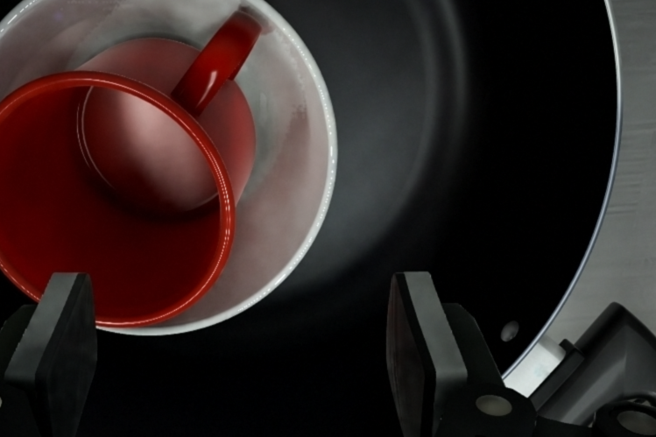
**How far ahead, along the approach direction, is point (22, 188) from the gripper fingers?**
0.137 m

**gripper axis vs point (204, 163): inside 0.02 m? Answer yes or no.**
no

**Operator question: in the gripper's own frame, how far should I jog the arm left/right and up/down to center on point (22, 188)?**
left by 0.082 m; down by 0.029 m

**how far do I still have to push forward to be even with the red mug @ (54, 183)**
0.161 m

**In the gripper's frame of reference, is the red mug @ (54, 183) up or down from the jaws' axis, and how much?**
down by 0.036 m

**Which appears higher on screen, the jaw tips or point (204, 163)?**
point (204, 163)

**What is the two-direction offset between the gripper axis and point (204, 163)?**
left by 0.017 m; down by 0.035 m

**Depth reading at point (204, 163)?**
0.347 m

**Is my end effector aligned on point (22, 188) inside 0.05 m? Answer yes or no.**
no

